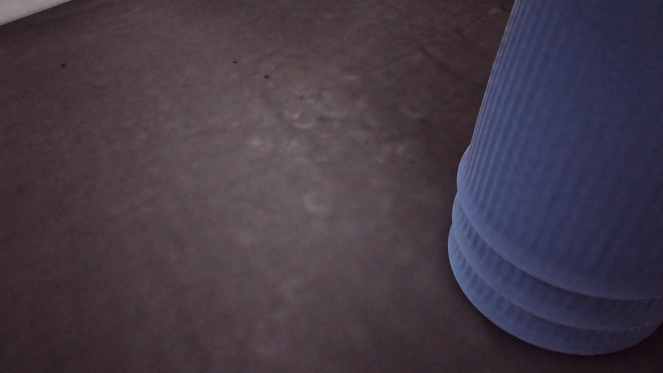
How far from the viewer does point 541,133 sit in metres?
0.11

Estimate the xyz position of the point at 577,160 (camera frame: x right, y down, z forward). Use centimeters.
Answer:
(5.9, -0.6, 10.7)

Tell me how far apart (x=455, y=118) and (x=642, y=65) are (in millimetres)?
164

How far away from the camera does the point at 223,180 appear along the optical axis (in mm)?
238

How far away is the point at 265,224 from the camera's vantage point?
0.21 meters

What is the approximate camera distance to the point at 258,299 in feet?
0.62

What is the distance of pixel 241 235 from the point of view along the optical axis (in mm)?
212

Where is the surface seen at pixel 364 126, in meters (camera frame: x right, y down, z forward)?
(0.019, -0.034, 0.255)

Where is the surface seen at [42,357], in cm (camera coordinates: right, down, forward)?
(-11.7, 6.9, 18.1)

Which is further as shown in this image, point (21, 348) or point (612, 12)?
point (21, 348)

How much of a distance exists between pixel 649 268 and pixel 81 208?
245 millimetres

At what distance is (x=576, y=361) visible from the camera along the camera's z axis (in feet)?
0.52

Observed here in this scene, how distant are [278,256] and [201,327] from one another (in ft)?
0.14

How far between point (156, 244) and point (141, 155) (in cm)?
6.9

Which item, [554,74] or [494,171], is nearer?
[554,74]

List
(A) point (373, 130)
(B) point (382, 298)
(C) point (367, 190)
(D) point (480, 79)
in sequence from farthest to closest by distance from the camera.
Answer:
(D) point (480, 79) > (A) point (373, 130) > (C) point (367, 190) > (B) point (382, 298)

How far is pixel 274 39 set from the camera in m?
0.33

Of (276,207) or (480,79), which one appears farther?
(480,79)

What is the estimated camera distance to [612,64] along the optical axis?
91 millimetres

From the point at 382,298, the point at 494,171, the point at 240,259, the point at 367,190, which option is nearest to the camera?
the point at 494,171

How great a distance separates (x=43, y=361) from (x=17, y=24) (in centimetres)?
35.0

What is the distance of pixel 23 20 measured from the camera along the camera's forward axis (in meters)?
0.41

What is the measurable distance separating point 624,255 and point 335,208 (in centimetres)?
12.4
